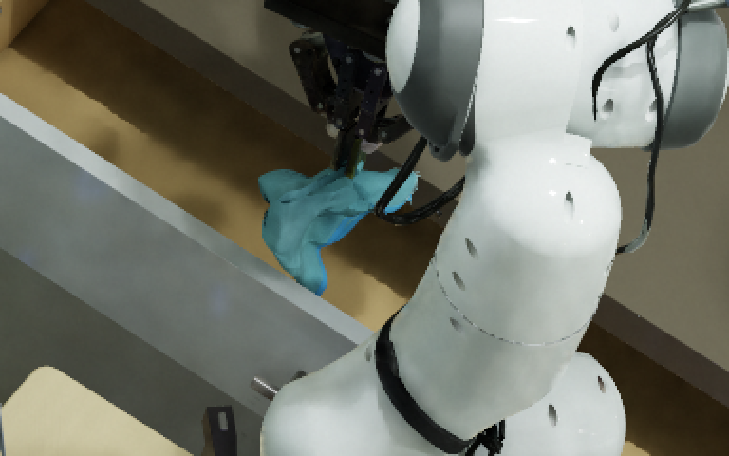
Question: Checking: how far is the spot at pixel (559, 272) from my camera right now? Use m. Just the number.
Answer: 2.58

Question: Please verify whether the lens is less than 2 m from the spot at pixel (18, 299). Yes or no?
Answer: No.

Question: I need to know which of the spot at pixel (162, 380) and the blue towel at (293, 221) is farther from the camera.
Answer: spot at pixel (162, 380)

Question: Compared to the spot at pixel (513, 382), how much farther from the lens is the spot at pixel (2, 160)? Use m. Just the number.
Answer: 0.67

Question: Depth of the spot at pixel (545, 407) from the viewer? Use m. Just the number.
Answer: 2.79

